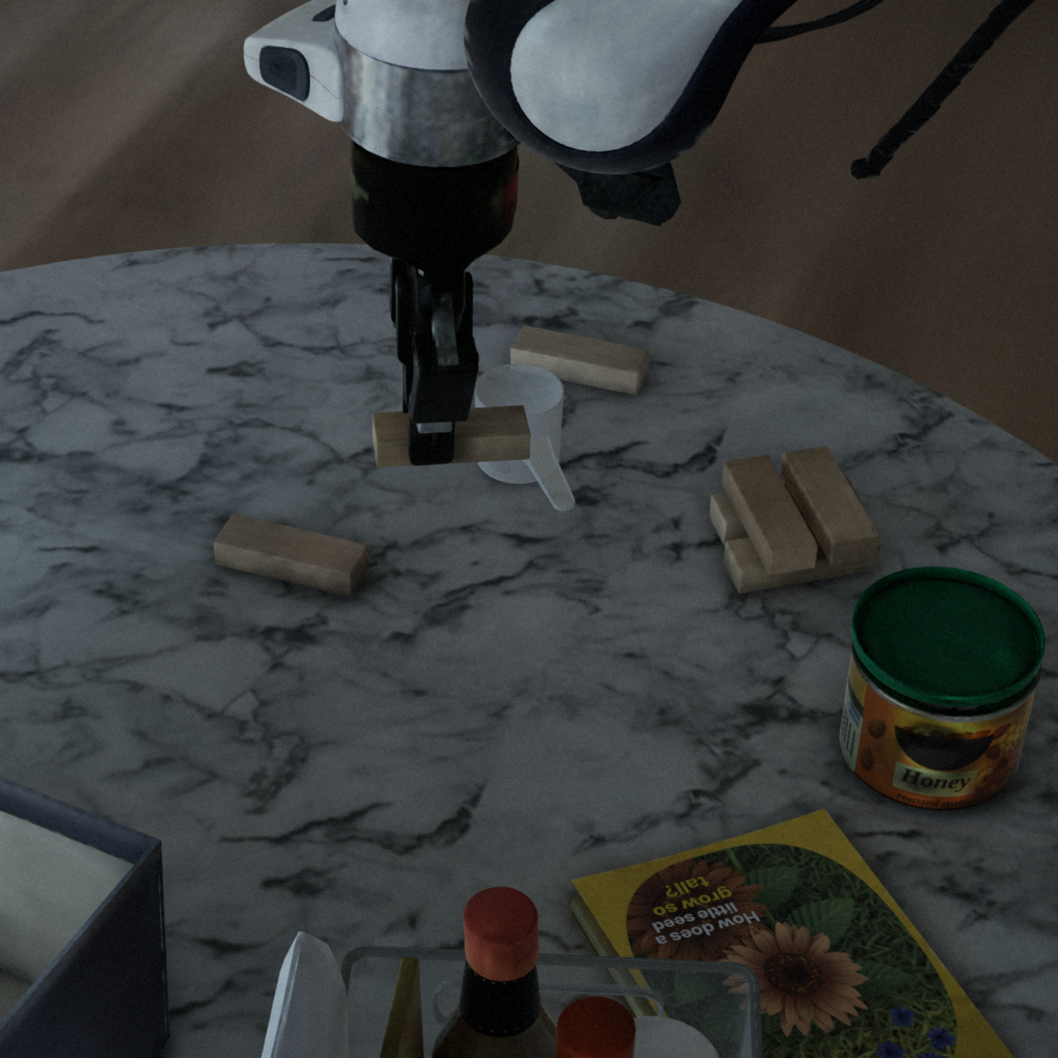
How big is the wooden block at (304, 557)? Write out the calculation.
Real size ≈ 7.8 cm
Endpoints: (216, 536), (366, 572)
Apparent size = √((366 − 216)² + (572 − 536)²) = 154 px
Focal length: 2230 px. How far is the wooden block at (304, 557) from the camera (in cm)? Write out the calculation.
Depth = focal length × real size / apparent size = 2230 × 7.8 / 154 = 112.9 cm
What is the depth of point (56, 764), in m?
1.033
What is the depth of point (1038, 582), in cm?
114.1
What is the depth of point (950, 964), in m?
0.953
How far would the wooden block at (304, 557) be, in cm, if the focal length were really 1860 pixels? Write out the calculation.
Depth = focal length × real size / apparent size = 1860 × 7.8 / 154 = 94.2 cm
